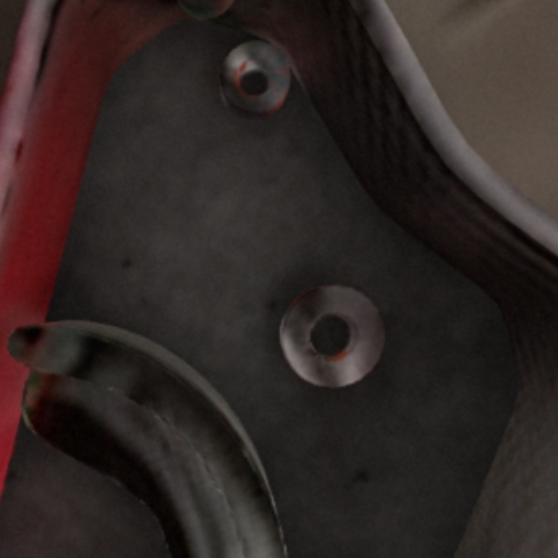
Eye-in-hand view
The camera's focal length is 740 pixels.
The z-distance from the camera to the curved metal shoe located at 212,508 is 0.115 metres.
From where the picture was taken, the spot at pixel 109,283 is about 0.134 metres away.
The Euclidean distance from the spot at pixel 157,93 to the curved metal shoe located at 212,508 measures 0.073 metres.
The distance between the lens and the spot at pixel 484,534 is 0.130 metres.
